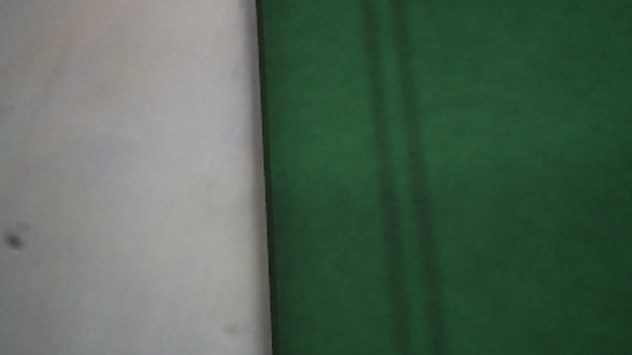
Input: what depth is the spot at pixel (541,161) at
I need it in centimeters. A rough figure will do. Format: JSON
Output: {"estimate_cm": 11}
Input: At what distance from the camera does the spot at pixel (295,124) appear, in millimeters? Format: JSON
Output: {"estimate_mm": 119}
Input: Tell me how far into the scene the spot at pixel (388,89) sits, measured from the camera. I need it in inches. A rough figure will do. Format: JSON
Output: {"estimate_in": 5}
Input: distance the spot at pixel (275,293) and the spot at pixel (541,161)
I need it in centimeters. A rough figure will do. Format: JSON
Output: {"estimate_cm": 3}
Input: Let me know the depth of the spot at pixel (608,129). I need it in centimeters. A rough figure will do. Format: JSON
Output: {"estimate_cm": 11}
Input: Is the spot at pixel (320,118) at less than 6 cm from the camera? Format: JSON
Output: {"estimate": false}
